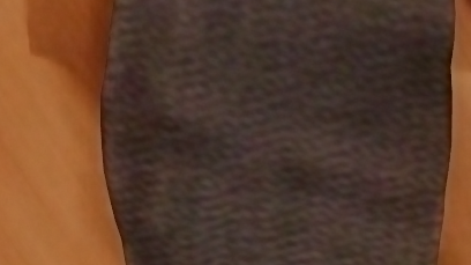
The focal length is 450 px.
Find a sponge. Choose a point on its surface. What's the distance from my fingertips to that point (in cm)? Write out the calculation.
Where the fingertips would meet: pixel (304, 165), depth ≈ 8.5 cm
Sponge: pixel (227, 97), depth ≈ 9.4 cm
Forward = object depth − fingertip depth = 9.4 − 8.5 = 0.9 cm
Right of the fingertips ≈ -1.5 cm
Down from the fingertips ≈ -1.2 cm
Straight-line distance = √(forward² + right² + down²) = √(0.9² + (-1.5)² + (-1.2)²) = 2.1 cm
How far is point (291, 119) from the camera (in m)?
0.10
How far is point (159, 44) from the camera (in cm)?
9.3
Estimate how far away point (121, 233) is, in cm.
10.0
